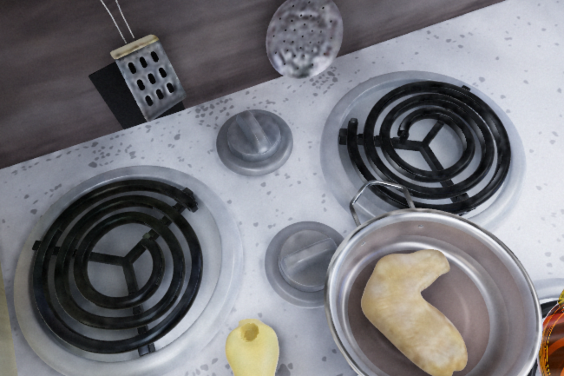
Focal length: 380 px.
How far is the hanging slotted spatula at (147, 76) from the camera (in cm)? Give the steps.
Real span: about 2.8 cm
Edges: (128, 87), (171, 64)
Span in pixels = sqrt((171 - 128)^2 + (87 - 64)^2) = 49 px
Distance from the camera = focal length * real span / span in pixels = 380 * 2.8 / 49 = 21.7 cm
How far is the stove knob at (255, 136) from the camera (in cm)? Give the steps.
Real span: about 3.7 cm
Edges: (227, 132), (280, 141)
Span in pixels = sqrt((280 - 227)^2 + (141 - 132)^2) = 54 px
Distance from the camera = focal length * real span / span in pixels = 380 * 3.7 / 54 = 26.0 cm
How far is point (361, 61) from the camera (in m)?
0.297
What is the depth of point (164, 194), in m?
0.238
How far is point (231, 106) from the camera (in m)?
0.284
